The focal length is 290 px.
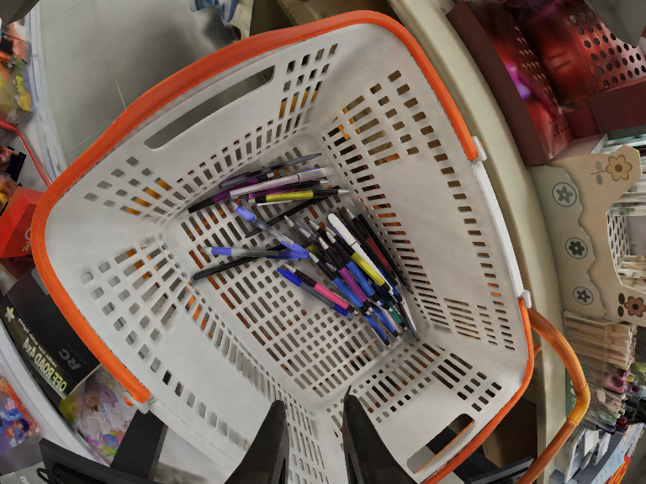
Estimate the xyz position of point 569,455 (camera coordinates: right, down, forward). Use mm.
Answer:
(551, 477, 359)

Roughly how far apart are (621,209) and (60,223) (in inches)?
23.31

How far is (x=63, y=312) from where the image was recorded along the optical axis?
136 millimetres

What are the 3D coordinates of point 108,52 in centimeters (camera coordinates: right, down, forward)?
(-88.1, -77.7, 79.4)

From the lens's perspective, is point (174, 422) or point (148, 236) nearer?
point (174, 422)

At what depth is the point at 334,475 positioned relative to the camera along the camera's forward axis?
12.70 inches

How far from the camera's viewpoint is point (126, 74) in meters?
0.831

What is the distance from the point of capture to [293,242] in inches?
15.72

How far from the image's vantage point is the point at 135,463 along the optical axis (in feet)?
0.791

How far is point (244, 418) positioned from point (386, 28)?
15.30 inches

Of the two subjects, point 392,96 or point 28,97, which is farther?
point 28,97

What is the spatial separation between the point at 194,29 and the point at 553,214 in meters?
1.312

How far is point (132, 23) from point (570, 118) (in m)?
1.485

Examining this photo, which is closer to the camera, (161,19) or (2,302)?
(2,302)

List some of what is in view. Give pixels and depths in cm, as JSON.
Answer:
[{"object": "white basket", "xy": [216, 382], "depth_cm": 26.2}]

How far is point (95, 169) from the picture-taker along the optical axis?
0.146 m

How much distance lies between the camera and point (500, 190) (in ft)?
1.054

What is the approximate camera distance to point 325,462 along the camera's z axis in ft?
1.108
